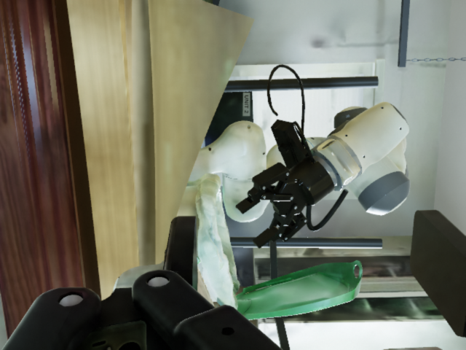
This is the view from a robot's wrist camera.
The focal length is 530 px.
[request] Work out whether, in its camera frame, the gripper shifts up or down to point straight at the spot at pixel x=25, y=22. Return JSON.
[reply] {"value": "up"}
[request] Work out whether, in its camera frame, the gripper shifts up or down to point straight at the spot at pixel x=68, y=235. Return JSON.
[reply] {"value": "down"}
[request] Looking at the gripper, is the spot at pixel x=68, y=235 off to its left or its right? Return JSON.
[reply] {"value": "left"}
